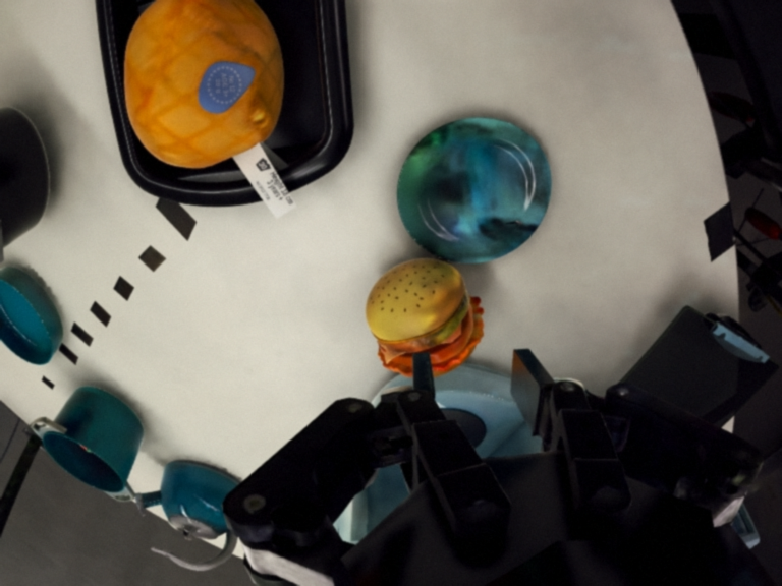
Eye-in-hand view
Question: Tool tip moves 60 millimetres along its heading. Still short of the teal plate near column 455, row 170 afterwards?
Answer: yep

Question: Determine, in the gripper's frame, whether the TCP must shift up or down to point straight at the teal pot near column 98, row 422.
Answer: down

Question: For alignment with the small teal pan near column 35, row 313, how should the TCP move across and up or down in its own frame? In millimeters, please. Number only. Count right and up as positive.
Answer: (-414, -23)

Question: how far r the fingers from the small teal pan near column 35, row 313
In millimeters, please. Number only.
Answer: 434

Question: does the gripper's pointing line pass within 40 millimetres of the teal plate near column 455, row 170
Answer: nope

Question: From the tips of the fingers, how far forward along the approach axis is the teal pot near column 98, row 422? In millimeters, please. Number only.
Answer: 127

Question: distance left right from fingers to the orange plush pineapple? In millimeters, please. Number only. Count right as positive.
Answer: -128

